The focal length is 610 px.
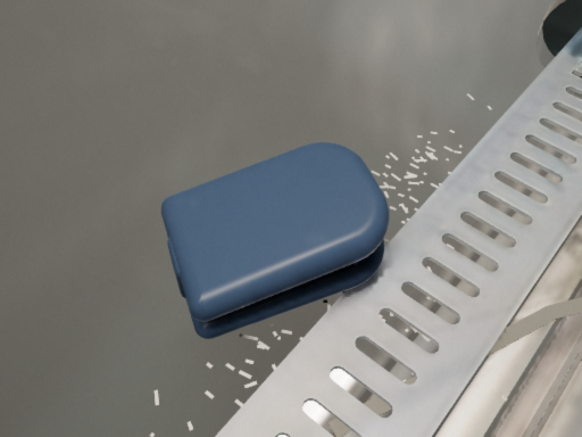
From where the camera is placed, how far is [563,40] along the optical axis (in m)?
0.324

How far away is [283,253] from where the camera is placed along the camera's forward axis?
0.155 metres

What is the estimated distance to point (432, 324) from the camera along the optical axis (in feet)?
0.545

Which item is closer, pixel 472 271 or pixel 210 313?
pixel 210 313

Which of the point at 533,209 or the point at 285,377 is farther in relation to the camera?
the point at 533,209

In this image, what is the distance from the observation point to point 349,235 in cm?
15.8

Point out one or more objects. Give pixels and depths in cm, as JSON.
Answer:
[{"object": "blue clip", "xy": [306, 206], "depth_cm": 16.5}]

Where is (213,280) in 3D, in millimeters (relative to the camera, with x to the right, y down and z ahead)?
(-19, 15, 152)

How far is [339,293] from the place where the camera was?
16.8 cm

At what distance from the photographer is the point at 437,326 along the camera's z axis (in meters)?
0.166

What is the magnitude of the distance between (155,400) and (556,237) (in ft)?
0.412

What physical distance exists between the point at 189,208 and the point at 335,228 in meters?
0.040

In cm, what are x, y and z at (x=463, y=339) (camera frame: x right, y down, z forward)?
(4.6, 3.2, 16.4)

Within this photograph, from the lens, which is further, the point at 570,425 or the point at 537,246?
the point at 537,246

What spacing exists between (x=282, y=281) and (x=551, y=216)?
0.093 m

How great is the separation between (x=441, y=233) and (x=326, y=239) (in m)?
0.045

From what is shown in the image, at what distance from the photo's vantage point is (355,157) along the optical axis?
0.175 m

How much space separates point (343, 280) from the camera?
0.545ft
